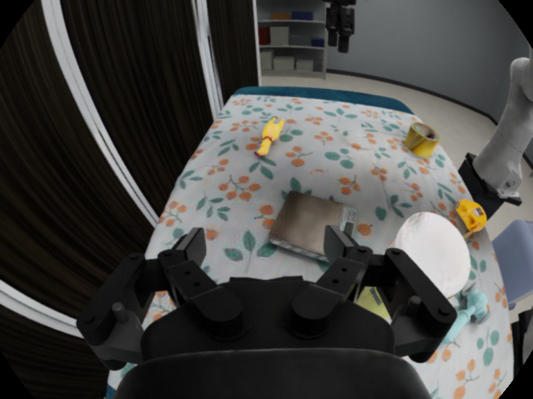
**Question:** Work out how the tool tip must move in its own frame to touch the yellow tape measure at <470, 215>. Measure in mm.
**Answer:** right by 424 mm; down by 40 mm; forward by 125 mm

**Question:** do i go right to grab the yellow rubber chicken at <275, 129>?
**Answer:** yes

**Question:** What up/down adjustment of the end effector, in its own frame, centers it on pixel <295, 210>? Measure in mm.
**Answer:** down by 37 mm

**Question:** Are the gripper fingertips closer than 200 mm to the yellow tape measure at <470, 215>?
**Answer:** no

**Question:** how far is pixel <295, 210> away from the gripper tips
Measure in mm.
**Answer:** 193 mm

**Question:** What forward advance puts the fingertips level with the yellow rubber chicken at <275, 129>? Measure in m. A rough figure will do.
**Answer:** 0.36 m

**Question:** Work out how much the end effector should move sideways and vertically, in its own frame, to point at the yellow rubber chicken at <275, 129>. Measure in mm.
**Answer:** right by 29 mm; up by 104 mm

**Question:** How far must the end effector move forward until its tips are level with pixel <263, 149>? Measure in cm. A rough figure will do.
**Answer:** 32 cm

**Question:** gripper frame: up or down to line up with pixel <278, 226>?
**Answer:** down

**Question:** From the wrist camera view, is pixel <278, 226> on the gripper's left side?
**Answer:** no

